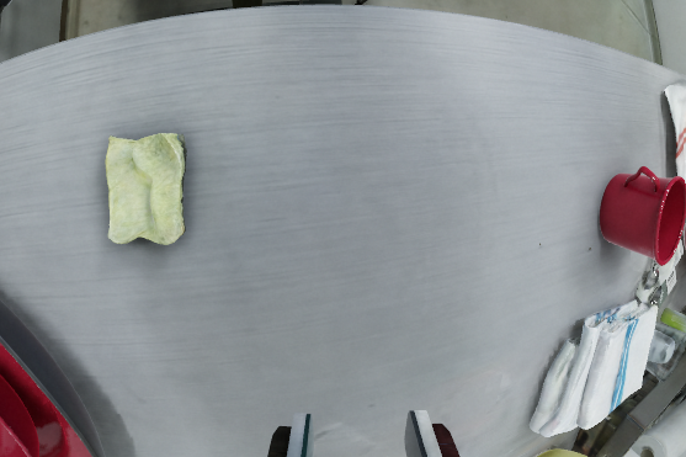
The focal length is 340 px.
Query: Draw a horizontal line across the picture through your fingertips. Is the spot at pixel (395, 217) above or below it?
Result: Above
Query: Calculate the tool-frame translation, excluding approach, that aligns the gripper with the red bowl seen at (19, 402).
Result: Left 27.4 cm; down 8.6 cm
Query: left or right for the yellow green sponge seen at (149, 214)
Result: Left
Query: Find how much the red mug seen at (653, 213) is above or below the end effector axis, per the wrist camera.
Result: Up 5.8 cm
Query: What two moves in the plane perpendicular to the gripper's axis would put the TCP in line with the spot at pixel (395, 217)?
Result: Right 3.0 cm; up 6.0 cm
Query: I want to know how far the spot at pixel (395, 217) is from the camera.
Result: About 23.3 cm
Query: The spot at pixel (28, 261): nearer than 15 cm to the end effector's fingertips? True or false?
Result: False
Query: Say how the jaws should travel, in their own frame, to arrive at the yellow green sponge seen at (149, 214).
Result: Left 12.2 cm; up 6.9 cm; forward 7.9 cm
